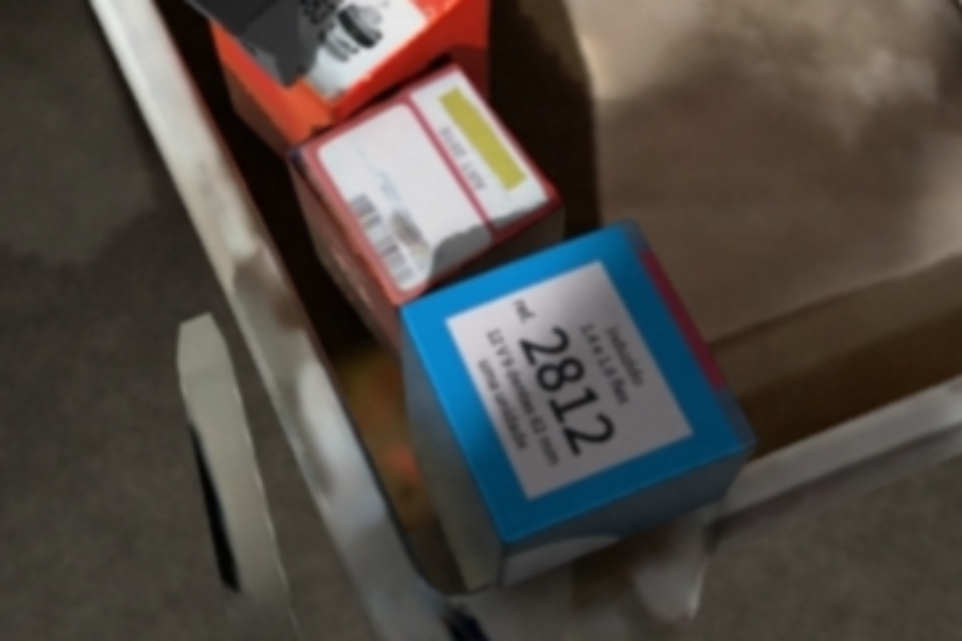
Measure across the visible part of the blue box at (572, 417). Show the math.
True size ~ 7.2 cm
Edges: (509, 262), (622, 540)
Size in the image = sqrt((622 - 509)**2 + (540 - 262)**2) = 300 px
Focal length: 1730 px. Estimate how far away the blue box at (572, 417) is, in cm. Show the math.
Depth = focal length * true size / size in the image = 1730 * 7.2 / 300 = 41.5 cm
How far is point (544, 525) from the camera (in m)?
0.38
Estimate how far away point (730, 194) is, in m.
0.56
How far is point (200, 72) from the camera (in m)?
0.59
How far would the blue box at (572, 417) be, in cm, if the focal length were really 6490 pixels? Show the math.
Depth = focal length * true size / size in the image = 6490 * 7.2 / 300 = 155.8 cm
